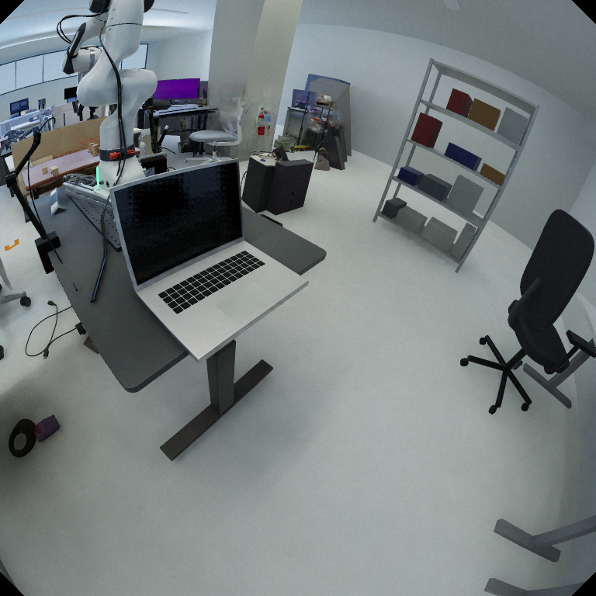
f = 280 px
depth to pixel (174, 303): 48.7 cm
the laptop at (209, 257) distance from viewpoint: 61.2 cm
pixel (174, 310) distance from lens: 47.5 cm
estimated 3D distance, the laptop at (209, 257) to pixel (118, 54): 65.1 cm
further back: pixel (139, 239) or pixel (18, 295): pixel (18, 295)
